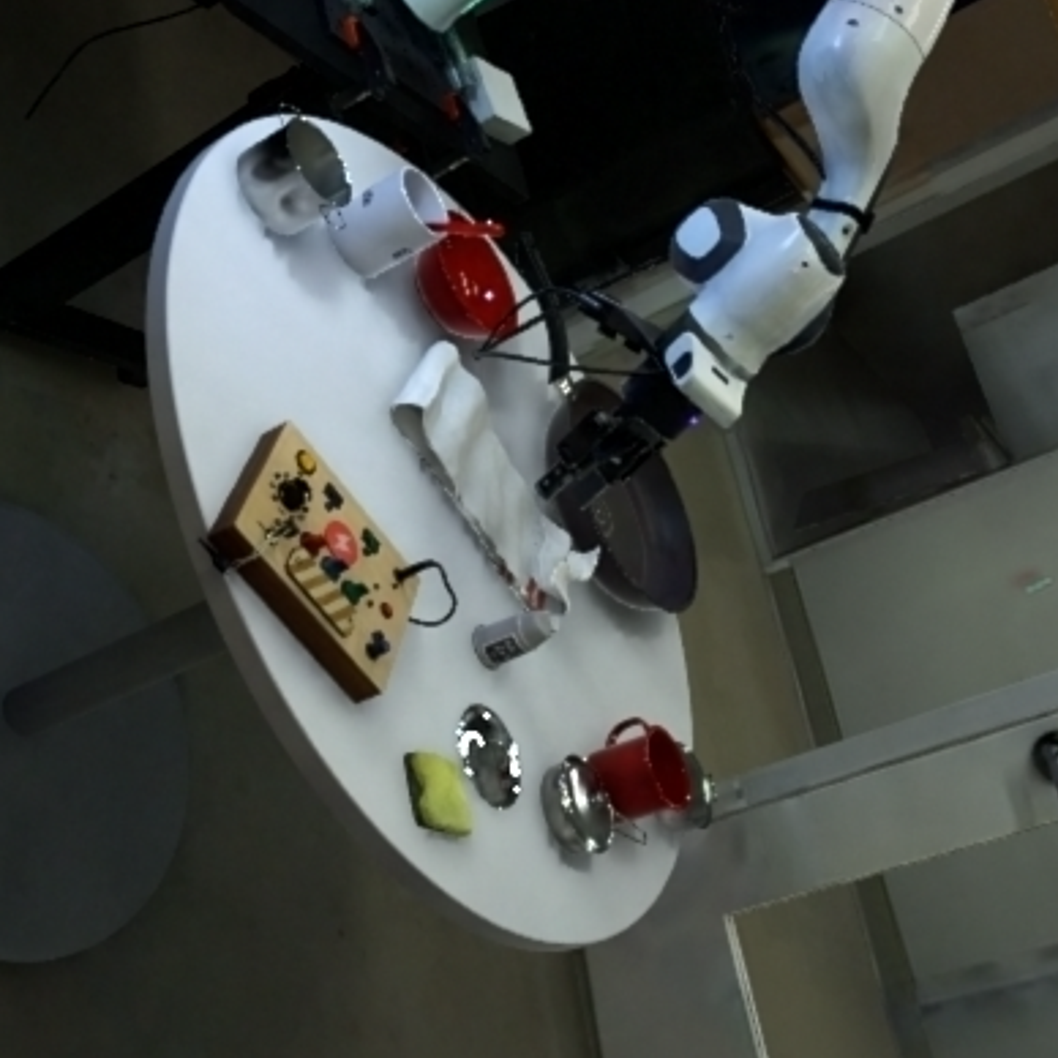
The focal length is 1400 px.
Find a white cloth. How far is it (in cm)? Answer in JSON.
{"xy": [489, 484], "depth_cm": 148.3}
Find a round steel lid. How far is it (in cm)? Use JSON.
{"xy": [584, 816], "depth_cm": 134.5}
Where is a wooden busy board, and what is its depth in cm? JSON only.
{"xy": [290, 565], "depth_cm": 109.4}
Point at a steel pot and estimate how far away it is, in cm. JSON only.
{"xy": [306, 162], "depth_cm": 137.9}
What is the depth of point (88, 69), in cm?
249.0
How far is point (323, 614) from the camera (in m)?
1.112
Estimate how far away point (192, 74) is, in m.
2.791
